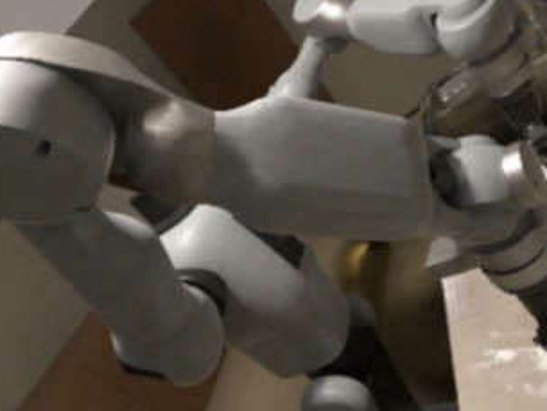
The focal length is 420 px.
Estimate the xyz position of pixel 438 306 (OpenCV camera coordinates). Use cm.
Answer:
(84.7, 50.8, 198.1)

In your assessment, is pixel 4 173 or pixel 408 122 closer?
pixel 4 173

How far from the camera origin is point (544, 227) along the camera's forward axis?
35.2 cm

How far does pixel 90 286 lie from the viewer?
14.91 inches

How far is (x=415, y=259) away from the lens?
7.818 ft

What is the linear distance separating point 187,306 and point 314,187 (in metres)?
0.262

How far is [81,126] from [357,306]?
745 millimetres

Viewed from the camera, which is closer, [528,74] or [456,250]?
[456,250]

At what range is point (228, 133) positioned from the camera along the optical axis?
0.302 metres

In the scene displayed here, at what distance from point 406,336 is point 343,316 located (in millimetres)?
1378

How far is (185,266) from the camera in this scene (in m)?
0.618

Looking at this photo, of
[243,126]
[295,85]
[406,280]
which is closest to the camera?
[243,126]

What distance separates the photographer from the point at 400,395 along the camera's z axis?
0.921 metres

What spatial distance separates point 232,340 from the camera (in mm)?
708

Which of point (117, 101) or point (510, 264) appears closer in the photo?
point (117, 101)

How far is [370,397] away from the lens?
0.748 metres

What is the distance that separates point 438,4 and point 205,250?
18.19 inches

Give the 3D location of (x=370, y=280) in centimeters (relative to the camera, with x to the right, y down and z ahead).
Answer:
(62.4, 47.3, 252.4)

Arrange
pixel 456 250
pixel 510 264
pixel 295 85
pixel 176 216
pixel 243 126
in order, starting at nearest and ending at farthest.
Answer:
pixel 243 126 < pixel 510 264 < pixel 456 250 < pixel 176 216 < pixel 295 85

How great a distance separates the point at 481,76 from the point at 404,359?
163.9 centimetres

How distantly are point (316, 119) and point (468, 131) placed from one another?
86.0 cm

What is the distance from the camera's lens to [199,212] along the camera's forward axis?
655 millimetres

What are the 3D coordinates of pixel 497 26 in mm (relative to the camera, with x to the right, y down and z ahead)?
(283, -223, 506)
